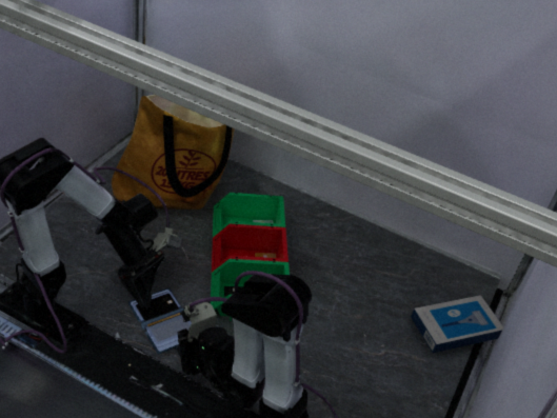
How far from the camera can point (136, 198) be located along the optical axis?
161.1cm

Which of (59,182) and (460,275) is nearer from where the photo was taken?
(59,182)

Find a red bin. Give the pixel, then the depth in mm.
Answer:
(226,246), 1830 mm

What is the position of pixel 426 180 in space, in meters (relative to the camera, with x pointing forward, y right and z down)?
(0.596, 0.122, -0.023)

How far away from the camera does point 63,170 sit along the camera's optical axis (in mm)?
1337

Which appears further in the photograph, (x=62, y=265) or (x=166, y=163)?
(x=166, y=163)

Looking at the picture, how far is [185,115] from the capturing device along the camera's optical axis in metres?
2.039

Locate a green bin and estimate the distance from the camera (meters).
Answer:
(226, 212), 1.915 meters

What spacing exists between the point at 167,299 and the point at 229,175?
1.667 ft

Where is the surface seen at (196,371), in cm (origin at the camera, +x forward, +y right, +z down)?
(149.1, -16.9, 33.4)

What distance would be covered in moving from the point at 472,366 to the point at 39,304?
101.0 cm

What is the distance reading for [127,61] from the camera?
68.4cm

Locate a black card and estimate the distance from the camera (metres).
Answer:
(166, 304), 1.660 metres

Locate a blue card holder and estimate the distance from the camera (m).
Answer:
(157,335), 1.589 m

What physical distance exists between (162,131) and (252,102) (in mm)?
1162

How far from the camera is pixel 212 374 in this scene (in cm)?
138.9

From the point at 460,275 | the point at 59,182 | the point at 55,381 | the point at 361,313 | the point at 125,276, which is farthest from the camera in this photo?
the point at 460,275

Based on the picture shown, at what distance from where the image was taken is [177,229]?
1869 millimetres

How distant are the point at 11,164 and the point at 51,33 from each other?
0.674m

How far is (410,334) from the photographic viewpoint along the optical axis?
5.601 feet

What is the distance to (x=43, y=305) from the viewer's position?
5.033ft
